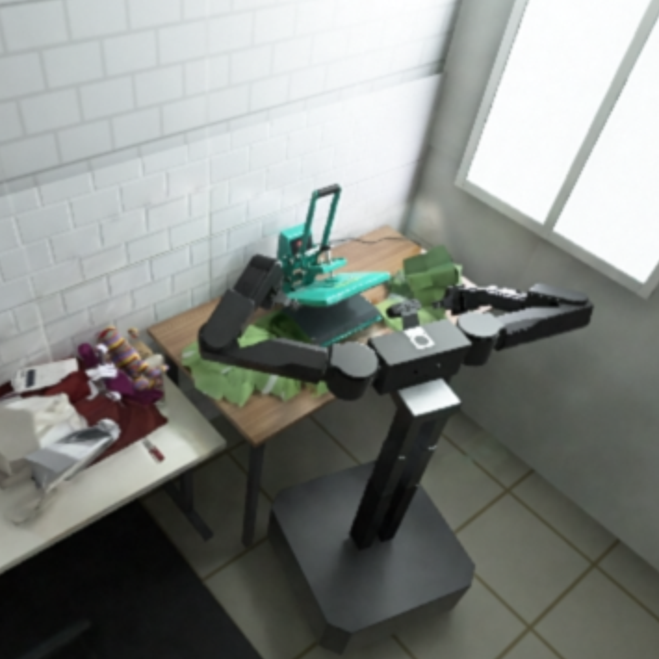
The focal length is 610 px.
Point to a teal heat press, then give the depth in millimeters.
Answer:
(325, 322), 2181 millimeters

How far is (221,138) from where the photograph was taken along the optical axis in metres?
1.954

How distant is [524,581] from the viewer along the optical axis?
2.427 metres

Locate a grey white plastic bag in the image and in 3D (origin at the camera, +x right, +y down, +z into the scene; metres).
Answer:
(43,468), at (-0.805, 0.387, 1.617)

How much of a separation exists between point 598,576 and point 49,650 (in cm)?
216.2

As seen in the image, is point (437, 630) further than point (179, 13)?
Yes

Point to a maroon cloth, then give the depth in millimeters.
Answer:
[143,418], 1877 millimeters

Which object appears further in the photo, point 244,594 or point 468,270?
point 468,270

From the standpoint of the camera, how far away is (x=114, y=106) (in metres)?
1.660

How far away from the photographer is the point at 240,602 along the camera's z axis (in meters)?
2.158

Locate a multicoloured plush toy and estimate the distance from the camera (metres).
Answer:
(112,338), 1.957 metres

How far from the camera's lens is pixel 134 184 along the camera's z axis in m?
1.816

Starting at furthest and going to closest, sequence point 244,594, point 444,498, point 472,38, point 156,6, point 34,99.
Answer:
point 444,498, point 472,38, point 244,594, point 156,6, point 34,99

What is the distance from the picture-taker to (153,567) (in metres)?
2.198

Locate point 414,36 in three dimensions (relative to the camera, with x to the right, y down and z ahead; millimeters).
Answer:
(276, -978, 2340)

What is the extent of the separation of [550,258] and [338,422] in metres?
1.126

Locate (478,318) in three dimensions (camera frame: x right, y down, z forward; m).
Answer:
(0.413, -0.021, 1.816)

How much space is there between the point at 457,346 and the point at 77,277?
113.1cm

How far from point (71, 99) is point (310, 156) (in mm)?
904

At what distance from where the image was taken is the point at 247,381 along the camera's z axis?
1.932 m

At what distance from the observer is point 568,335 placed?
8.287 feet
